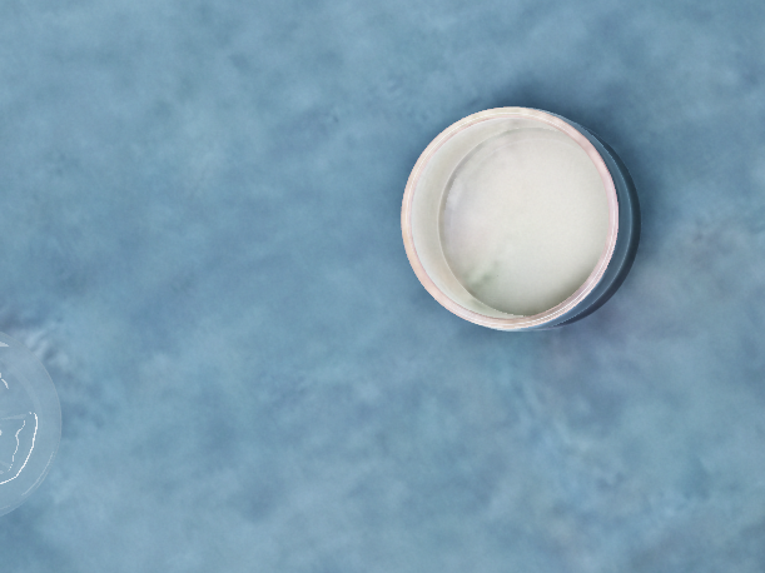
Could you tell me the width of the small black cup? Answer in cm. Digits only.
Answer: 6.5
For this image, determine the depth of the small black cup. Answer in cm. Digits only.
Answer: 72.3
